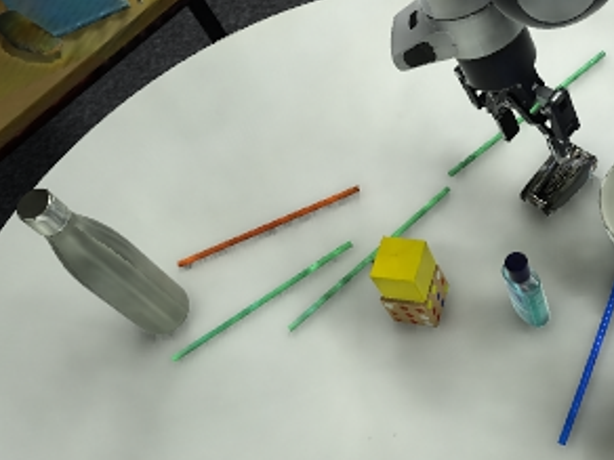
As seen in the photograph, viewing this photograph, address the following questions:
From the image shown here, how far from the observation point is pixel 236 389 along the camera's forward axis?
3.156 feet

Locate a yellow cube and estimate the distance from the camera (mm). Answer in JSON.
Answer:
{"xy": [406, 261], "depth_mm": 841}

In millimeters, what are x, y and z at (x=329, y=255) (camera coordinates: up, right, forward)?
(-31, 28, 1000)

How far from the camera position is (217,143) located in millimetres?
1172

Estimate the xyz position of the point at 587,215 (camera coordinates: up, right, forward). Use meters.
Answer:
(0.018, 0.318, 0.905)

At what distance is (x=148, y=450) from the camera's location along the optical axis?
3.166 ft

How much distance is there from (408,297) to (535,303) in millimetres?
134

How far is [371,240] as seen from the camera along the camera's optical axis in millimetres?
998

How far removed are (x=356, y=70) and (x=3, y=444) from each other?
0.65 meters

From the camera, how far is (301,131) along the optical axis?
1.13 metres

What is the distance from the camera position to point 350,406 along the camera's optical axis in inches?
35.30

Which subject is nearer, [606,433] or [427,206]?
[606,433]

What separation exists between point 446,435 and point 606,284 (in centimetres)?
23.8

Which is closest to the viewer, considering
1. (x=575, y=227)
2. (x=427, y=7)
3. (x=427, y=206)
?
(x=427, y=7)

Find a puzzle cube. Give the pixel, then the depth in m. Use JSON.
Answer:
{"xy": [432, 303], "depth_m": 0.878}

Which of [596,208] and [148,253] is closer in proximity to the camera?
[596,208]

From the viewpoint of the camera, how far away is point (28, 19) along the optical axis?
1426mm

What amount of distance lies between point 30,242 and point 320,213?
1.386ft

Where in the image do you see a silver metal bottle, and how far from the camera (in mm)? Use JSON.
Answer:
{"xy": [129, 297], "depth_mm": 954}

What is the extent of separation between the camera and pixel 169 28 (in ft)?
8.31
